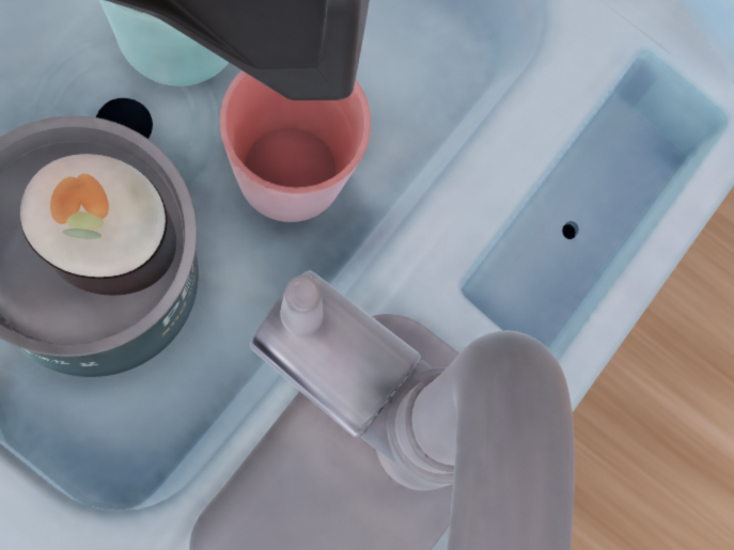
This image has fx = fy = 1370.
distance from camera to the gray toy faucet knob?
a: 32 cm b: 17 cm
a
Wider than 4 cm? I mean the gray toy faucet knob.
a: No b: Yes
a
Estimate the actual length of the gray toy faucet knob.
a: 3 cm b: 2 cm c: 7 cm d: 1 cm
a
